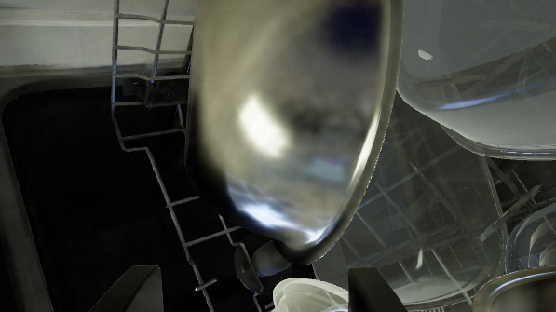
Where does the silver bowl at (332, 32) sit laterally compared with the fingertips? 36 mm to the right.
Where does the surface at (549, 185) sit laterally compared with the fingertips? 176 mm to the right.
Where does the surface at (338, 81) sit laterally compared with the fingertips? 40 mm to the right.
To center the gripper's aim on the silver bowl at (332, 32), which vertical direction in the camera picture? Up.
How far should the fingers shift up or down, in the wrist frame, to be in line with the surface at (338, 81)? 68 mm up.
